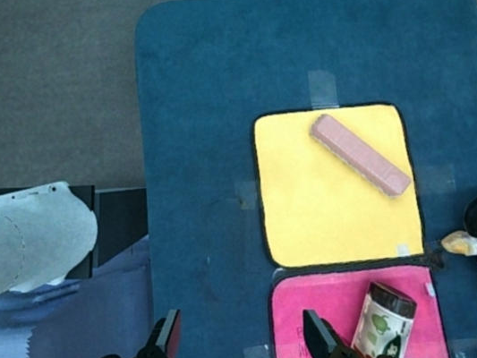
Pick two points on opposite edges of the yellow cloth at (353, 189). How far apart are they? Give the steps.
Physical span ≈ 36.3 cm
Edges: (329, 72), (368, 260)
Apparent span = √((368 − 329)² + (260 − 72)²) = 192 px
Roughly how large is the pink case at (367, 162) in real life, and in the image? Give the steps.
Physical span ≈ 19.7 cm
Edges: (315, 120), (404, 191)
Apparent span = √((404 − 315)² + (191 − 120)²) = 114 px
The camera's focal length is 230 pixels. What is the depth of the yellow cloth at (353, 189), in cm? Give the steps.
Depth = focal length × physical span ÷ apparent span = 230 × 36.3 ÷ 192 = 43.5 cm
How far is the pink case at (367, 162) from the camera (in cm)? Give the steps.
Depth = focal length × physical span ÷ apparent span = 230 × 19.7 ÷ 114 = 39.7 cm
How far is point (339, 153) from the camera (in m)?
0.436
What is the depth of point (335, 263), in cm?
42.7
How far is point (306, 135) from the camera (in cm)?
45.4
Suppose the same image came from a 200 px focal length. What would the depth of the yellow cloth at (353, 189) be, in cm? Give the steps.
Depth = focal length × physical span ÷ apparent span = 200 × 36.3 ÷ 192 = 37.8 cm
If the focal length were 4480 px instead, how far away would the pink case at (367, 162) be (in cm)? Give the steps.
Depth = focal length × physical span ÷ apparent span = 4480 × 19.7 ÷ 114 = 774.2 cm
